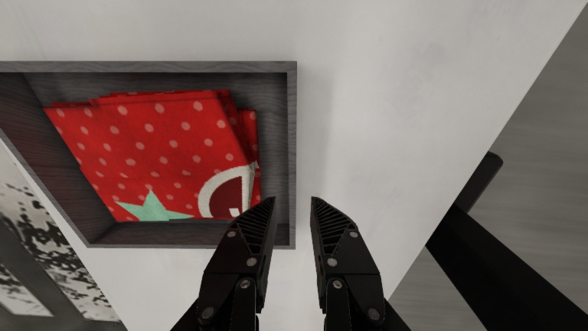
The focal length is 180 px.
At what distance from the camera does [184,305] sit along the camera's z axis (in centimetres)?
39.9

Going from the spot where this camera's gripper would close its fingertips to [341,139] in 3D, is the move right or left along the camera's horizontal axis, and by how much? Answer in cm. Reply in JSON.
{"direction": "right", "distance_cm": 5.8}

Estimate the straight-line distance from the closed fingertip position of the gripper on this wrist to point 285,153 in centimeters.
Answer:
8.9

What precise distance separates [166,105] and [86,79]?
0.318 feet

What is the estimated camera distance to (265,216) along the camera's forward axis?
121 millimetres

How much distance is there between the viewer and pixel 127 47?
17.6 centimetres

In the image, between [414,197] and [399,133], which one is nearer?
[399,133]

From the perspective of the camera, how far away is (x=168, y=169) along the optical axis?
20.4 cm

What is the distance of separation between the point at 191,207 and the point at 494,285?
2.585ft

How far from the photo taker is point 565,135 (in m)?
0.98

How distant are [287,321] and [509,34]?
0.59 m

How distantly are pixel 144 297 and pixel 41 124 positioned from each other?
378 mm

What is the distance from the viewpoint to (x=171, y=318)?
1.400ft

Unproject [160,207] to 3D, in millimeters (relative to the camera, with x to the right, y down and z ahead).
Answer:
(-176, 55, 239)

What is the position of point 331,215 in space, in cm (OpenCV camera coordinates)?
(2.6, 3.4, 12.3)

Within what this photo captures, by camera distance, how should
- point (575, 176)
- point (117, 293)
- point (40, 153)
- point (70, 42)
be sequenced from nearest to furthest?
point (70, 42) < point (40, 153) < point (117, 293) < point (575, 176)

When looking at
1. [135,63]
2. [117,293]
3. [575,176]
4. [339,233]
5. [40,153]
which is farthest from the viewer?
[575,176]

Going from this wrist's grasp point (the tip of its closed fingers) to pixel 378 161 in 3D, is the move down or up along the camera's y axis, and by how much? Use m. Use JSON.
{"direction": "up", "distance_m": 0.042}

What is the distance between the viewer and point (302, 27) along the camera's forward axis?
0.549ft

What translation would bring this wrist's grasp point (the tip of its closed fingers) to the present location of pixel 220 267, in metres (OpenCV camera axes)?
(-0.032, 0.009, -0.069)

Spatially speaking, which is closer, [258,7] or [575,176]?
[258,7]

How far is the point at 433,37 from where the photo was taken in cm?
17.0

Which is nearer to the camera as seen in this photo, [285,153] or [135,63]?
[135,63]

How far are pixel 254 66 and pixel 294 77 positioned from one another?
0.107 feet

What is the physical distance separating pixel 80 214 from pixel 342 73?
362mm

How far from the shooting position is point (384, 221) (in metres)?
0.28

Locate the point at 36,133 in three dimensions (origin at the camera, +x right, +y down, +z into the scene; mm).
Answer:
(-273, -34, 193)
